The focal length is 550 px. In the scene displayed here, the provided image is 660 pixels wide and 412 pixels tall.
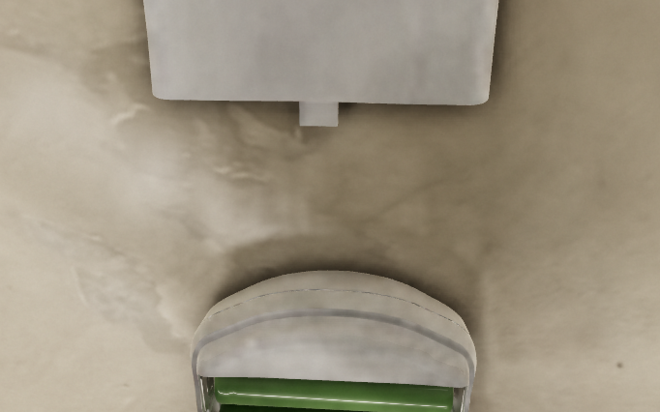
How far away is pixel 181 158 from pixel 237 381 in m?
0.041

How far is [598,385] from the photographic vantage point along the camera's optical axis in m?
0.118

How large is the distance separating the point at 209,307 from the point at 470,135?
0.061m

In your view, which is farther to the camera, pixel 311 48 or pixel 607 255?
pixel 607 255

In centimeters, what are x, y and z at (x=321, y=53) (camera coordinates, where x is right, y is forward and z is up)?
(-0.1, 7.9, 2.2)

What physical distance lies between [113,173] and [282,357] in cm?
4.4

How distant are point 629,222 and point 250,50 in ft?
0.237

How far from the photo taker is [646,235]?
0.099 metres

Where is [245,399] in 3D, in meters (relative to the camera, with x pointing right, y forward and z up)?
(-0.015, 0.101, -0.035)

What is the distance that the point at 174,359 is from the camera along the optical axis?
119mm

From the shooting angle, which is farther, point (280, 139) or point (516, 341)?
point (516, 341)

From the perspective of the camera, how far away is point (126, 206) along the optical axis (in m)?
0.100

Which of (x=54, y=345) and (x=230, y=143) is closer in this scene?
(x=230, y=143)

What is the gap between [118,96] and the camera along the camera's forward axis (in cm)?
9.0

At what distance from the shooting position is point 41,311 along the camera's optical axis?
0.372 feet

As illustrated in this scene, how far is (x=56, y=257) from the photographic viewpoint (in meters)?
0.106

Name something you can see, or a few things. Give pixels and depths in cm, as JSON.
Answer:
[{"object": "white wide remote control", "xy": [351, 336], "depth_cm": 9.2}]

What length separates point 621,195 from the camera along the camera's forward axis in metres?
0.096
